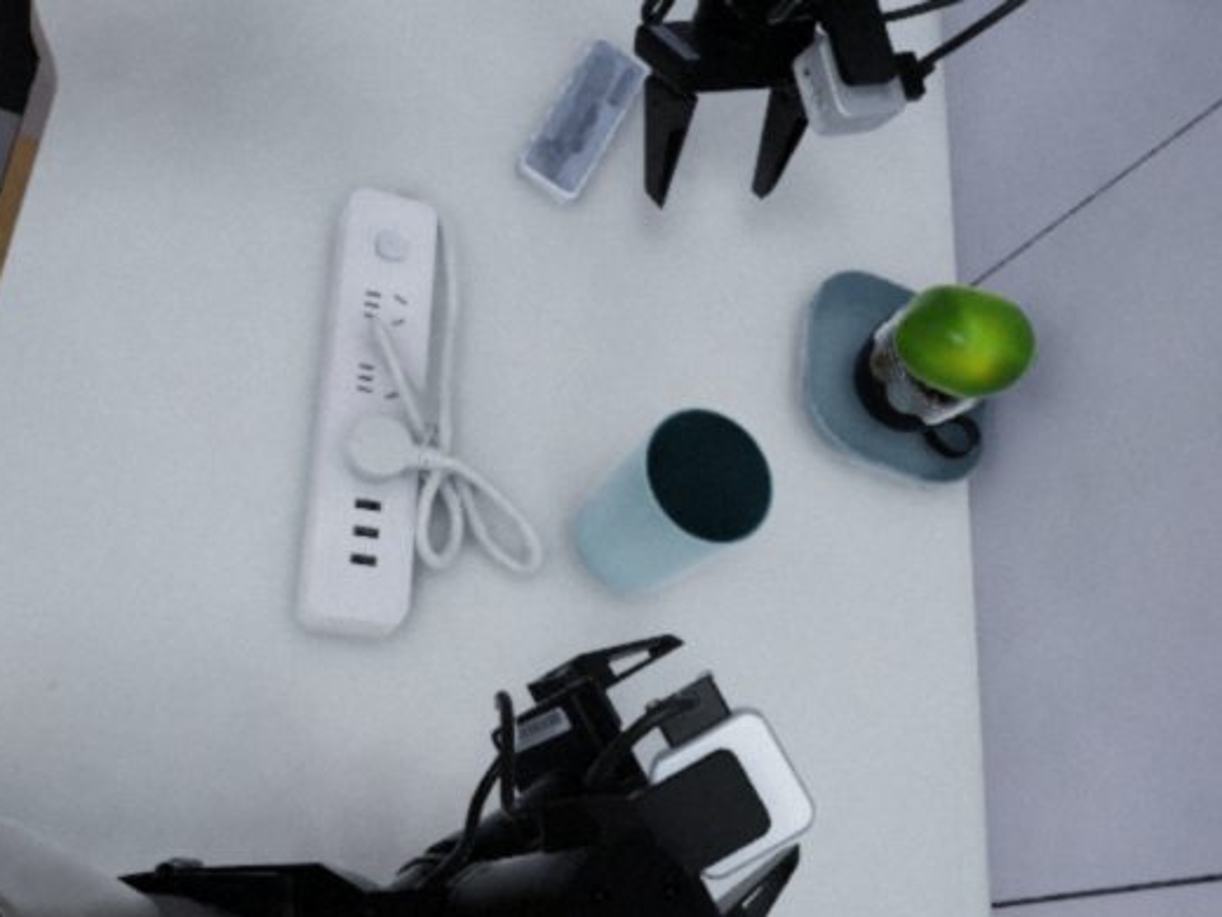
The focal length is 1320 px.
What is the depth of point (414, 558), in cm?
67.3
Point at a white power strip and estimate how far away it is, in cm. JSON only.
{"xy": [360, 497], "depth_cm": 64.0}
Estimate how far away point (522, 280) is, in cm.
76.2
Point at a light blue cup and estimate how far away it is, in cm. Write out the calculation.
Pixel: (680, 499)
Endpoints: (601, 583), (751, 432)
Apparent span = sqrt((751 - 601)**2 + (583 - 432)**2) = 213 px
Actual span ~ 11.5 cm
Depth = focal length * actual span / apparent span = 1320 * 11.5 / 213 = 71.3 cm
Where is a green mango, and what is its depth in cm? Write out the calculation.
Pixel: (936, 337)
Endpoints: (905, 309), (1028, 371)
Apparent span = sqrt((1028 - 905)**2 + (371 - 309)**2) = 138 px
Actual span ~ 8.0 cm
Depth = focal length * actual span / apparent span = 1320 * 8.0 / 138 = 76.5 cm
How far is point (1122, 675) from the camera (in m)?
0.691
